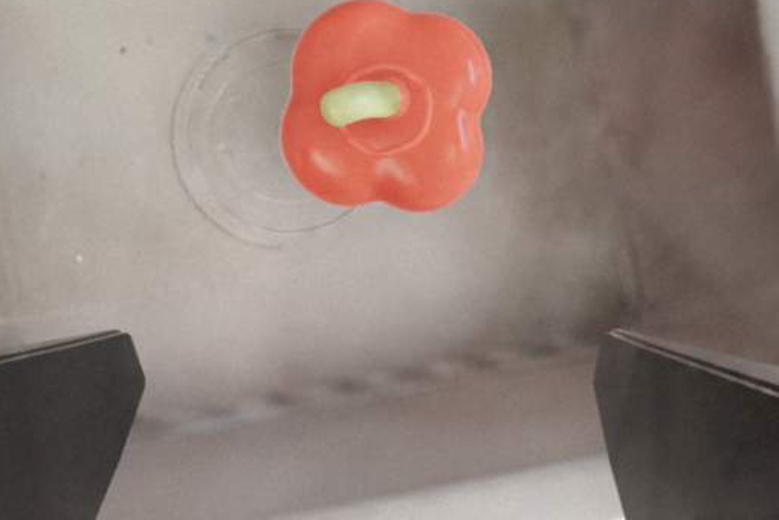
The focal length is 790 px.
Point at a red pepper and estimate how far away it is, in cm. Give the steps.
Pixel: (410, 107)
Endpoints: (374, 201), (397, 6)
Apparent size = √((397 - 374)² + (201 - 6)²) = 196 px
Physical size ≈ 4.2 cm
Distance from the camera = focal length · physical size / apparent size = 790 · 4.2 / 196 = 16.9 cm
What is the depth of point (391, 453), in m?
0.18
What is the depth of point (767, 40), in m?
0.15
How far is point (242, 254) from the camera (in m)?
0.22
